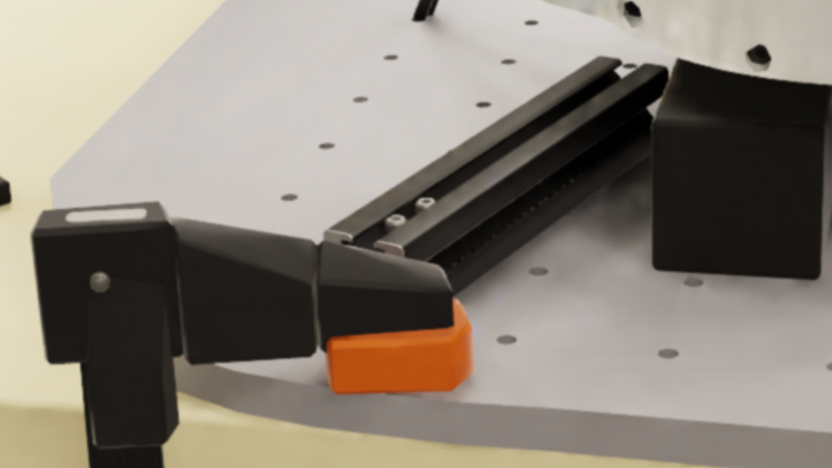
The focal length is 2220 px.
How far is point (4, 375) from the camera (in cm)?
60.1
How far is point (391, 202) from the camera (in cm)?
59.9
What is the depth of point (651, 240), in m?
0.63
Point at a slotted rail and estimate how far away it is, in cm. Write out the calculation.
Pixel: (479, 231)
Opposite edges: (481, 131), (544, 231)
Span in the image = √((544 - 481)² + (231 - 131)²) = 118 px
Actual span ≈ 3.4 cm
Depth = focal length × actual span / span in the image = 2220 × 3.4 / 118 = 64.0 cm
